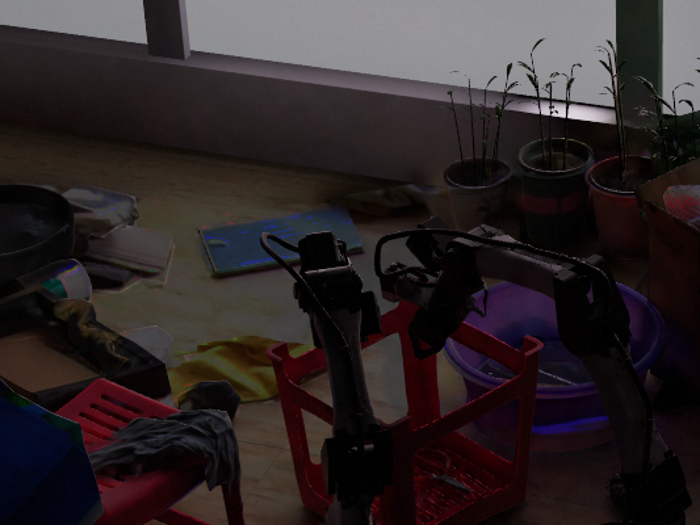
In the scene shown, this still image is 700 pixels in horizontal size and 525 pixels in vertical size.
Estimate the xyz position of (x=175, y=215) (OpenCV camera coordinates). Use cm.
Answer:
(-34.7, -9.3, 519.2)

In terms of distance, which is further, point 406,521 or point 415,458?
point 415,458

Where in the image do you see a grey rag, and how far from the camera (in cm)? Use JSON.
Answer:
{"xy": [209, 448], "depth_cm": 392.7}

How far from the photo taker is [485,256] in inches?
156.54

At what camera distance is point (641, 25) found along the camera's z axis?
489.6cm

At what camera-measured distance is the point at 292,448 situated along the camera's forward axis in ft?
13.915

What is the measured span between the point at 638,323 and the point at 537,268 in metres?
0.675

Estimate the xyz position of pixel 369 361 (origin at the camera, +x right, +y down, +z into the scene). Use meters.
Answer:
(0.035, 0.178, 4.683)

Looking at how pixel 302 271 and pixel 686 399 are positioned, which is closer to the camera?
pixel 302 271

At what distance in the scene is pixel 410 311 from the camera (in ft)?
14.241

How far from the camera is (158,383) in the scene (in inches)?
171.72

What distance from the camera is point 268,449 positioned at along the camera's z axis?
4460 mm

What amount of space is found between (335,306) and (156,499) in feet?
1.565

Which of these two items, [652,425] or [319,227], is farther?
[319,227]

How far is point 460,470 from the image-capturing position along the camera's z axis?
4.341 m

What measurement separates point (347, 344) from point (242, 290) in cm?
135.0

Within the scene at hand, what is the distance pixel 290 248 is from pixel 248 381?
2.815 feet

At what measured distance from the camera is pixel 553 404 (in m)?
4.342
